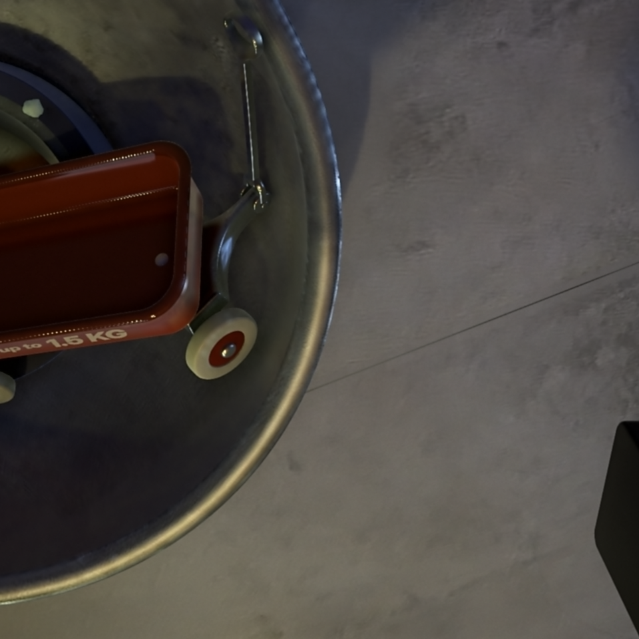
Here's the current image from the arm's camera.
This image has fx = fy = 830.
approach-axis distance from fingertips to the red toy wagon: 4 in
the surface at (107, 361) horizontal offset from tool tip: Left by 2 in
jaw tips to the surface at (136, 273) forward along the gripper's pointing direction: 4 in
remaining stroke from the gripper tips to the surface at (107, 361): 5 in
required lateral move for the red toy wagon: Left
